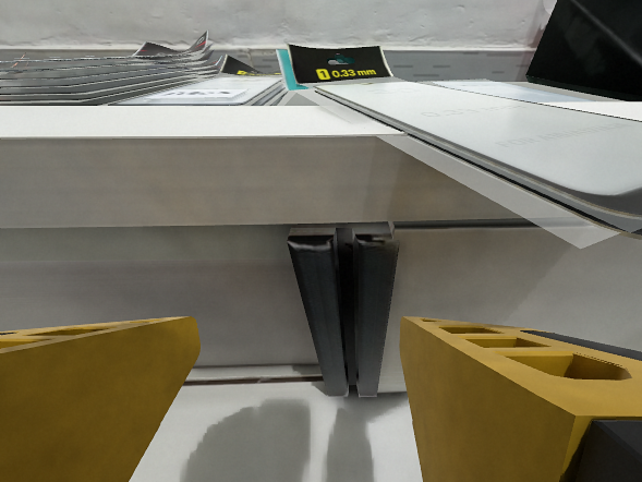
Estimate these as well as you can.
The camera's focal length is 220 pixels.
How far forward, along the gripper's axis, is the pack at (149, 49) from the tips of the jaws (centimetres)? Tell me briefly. 24.4 centimetres in the pointing direction.
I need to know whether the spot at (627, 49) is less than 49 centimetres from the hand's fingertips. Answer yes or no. Yes.
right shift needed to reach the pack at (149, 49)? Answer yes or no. No.
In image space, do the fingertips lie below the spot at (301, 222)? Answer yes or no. Yes.
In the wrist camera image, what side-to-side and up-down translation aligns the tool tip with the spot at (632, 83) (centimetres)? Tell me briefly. Move 21.3 centimetres to the right and 12.1 centimetres up.
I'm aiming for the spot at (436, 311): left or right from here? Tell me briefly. My answer: right.
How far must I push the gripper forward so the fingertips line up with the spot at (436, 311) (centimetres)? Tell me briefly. 4.3 centimetres or so.
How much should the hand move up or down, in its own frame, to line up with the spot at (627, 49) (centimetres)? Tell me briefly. Go 14.7 centimetres up.
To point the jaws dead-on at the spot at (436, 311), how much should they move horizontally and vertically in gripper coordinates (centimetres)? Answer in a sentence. Move the gripper 6.5 centimetres to the right and 1.6 centimetres down.
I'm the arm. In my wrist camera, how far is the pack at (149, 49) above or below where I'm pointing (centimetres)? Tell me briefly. Nudge it 21.5 centimetres up.
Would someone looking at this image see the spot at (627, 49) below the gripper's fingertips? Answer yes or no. No.
